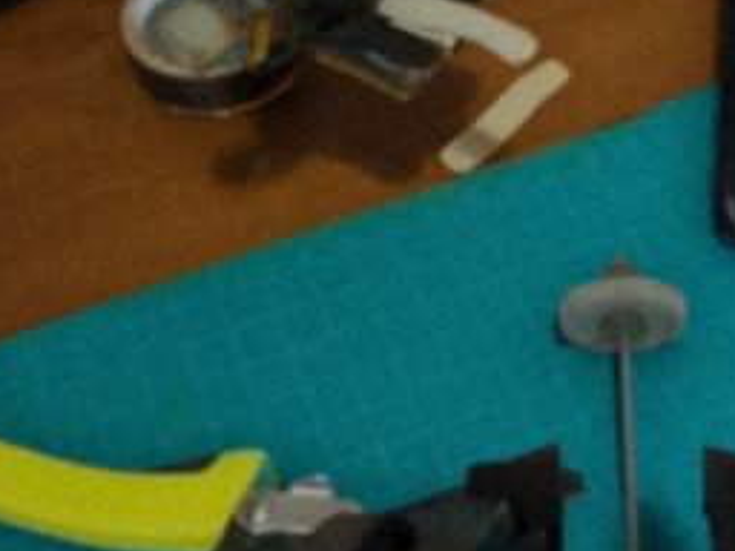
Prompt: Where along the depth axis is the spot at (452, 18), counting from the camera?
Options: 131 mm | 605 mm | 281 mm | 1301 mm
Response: 281 mm

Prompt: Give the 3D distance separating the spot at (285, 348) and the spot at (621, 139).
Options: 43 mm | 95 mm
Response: 95 mm

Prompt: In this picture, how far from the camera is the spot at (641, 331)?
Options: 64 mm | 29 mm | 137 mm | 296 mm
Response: 296 mm

